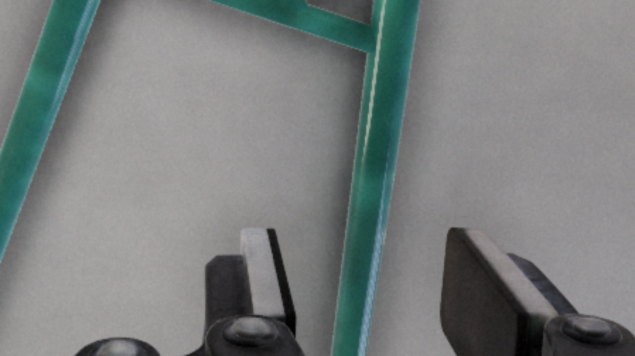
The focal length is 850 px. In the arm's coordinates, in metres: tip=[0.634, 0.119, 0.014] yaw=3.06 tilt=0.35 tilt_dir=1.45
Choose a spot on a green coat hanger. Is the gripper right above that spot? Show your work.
Green coat hanger: pixel (6, 201)
Going straight down, the gripper lands at: (340, 201)
Error right in the picture ≈ -0.069 m
Error up in the picture ≈ 0.009 m
Picture right, in the arm's axes = (cos(yaw), sin(yaw)) = (cos(3.06), sin(3.06)) = (-0.997, 0.082)
Picture up, in the arm's axes = (-sin(yaw), cos(yaw)) = (-0.082, -0.997)
Move = error right × picture right + error up × picture up = -0.069 × (-0.997, 0.082) + 0.009 × (-0.082, -0.997) = (0.068, -0.015) m
New position = tip + move = (0.634, 0.119) + (0.068, -0.015) = (0.702, 0.104) m
Length of the move = √(0.068² + (-0.015)²) = 0.070 m
Lined up (within 0.02 m)? 0.070 ≥ 0.02, so no
